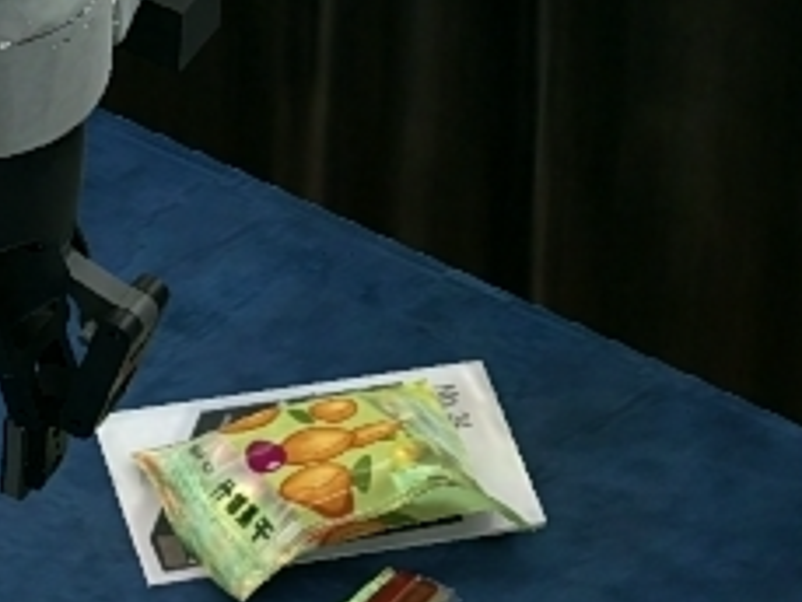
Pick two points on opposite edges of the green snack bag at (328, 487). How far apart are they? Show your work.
True span ≈ 10.6 cm
Endpoints: (172, 525), (469, 453)
Span in pixels = √((469 − 172)² + (525 − 453)²) = 306 px
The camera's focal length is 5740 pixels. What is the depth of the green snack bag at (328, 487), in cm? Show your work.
Distance from the camera = focal length × true span / span in pixels = 5740 × 10.6 / 306 = 198.8 cm
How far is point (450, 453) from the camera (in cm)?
194.6
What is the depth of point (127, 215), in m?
2.07
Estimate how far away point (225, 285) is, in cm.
204.9
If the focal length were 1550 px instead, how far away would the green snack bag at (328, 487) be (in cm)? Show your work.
Distance from the camera = focal length × true span / span in pixels = 1550 × 10.6 / 306 = 53.7 cm
